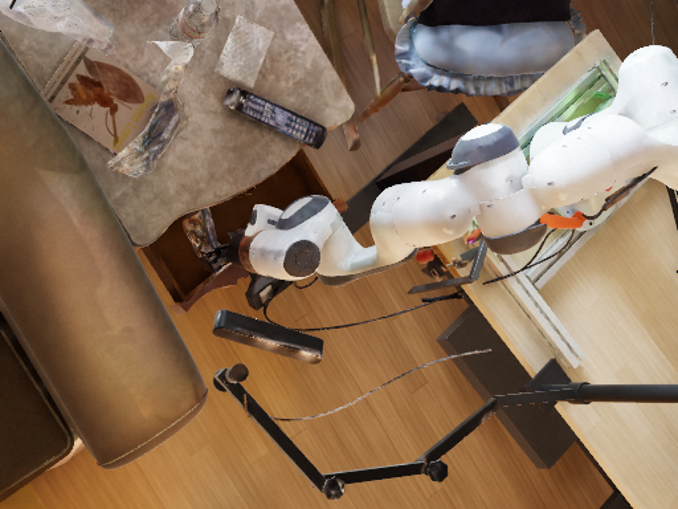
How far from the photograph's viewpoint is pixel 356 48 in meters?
2.87

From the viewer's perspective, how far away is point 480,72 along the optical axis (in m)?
2.48

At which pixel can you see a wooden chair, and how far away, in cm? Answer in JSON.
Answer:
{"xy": [388, 92], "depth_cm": 261.8}

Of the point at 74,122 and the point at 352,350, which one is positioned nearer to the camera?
the point at 74,122

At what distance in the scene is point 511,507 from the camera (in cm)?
290.6

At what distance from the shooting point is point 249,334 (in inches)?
62.83

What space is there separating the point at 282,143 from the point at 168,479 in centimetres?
90.2

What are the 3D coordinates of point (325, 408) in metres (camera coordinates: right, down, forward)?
(-0.035, 0.389, 2.738)

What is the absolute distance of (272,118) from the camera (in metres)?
2.15

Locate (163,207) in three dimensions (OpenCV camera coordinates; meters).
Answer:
(-0.335, -0.090, 2.073)

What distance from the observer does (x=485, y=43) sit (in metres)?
2.47

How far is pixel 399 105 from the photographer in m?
2.90

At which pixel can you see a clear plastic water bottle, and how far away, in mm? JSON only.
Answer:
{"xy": [192, 24], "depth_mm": 1968}

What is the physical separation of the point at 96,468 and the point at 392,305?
0.85 meters

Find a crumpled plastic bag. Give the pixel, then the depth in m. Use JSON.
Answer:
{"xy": [182, 49], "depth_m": 2.042}

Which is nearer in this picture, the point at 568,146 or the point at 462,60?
the point at 568,146

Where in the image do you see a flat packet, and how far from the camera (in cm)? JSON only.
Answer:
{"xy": [244, 62], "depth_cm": 215.1}

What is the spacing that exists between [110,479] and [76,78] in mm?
985

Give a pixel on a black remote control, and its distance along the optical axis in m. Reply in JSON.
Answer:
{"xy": [314, 135], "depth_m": 2.182}

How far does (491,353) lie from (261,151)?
2.971ft

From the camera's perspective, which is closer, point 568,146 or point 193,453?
point 568,146

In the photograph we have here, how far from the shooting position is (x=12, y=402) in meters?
2.02
